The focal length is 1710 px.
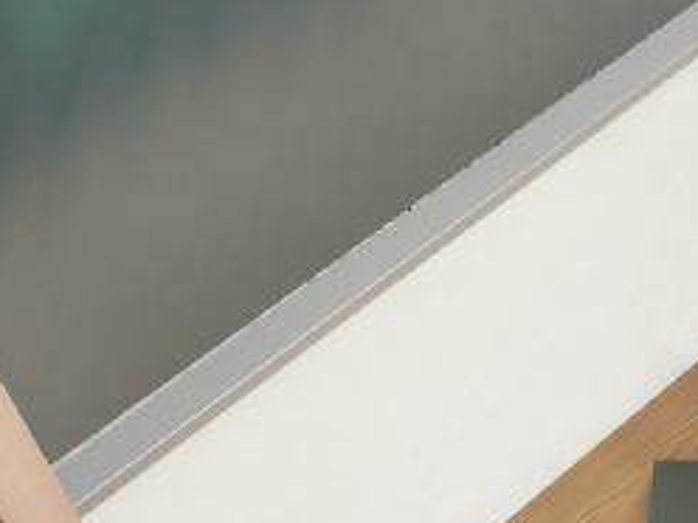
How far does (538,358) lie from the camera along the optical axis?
1.606m

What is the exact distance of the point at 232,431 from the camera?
139.8 centimetres

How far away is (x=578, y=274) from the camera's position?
1.587 meters

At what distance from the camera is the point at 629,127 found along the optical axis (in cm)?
153.9

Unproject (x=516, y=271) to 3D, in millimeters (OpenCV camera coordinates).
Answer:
(151, 9, 1530)

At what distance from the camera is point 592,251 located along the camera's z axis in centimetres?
158.5

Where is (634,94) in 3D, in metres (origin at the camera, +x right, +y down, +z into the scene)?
(0.256, -0.150, 1.516)

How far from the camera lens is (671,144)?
158.8 centimetres

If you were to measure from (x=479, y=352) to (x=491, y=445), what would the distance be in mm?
118

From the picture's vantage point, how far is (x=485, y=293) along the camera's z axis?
151.7 cm

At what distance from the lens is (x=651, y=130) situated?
1.560 meters

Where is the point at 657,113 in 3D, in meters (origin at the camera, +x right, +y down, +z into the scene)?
(0.284, -0.136, 1.555)

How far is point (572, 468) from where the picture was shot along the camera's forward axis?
171.2cm
